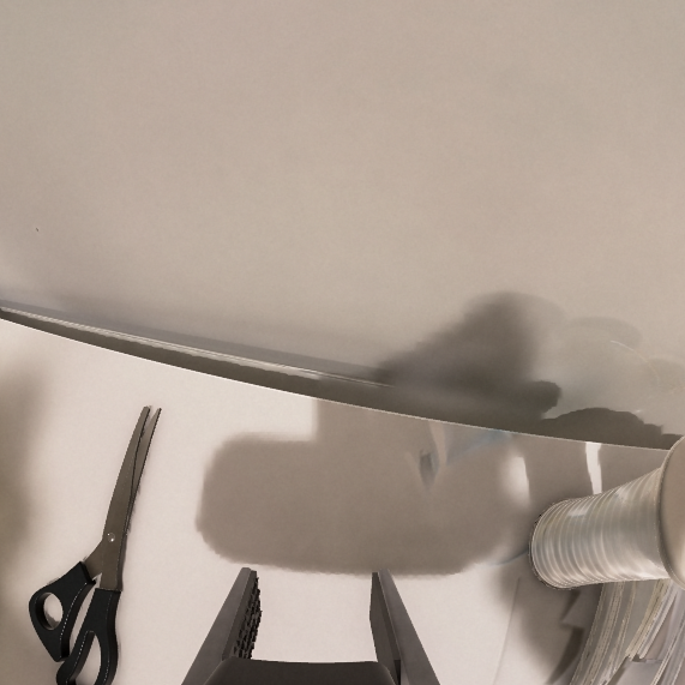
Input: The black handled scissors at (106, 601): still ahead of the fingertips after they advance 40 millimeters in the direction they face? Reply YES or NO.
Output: NO
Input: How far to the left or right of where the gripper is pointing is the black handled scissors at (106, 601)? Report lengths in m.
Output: 0.122 meters to the left
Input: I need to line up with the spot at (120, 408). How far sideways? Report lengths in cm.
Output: 14.2 centimeters to the left
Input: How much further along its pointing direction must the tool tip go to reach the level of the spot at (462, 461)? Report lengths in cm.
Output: 6.2 centimeters
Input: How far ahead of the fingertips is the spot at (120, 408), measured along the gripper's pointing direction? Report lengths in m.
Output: 0.109 meters
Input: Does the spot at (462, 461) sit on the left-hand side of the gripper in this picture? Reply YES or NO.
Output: NO
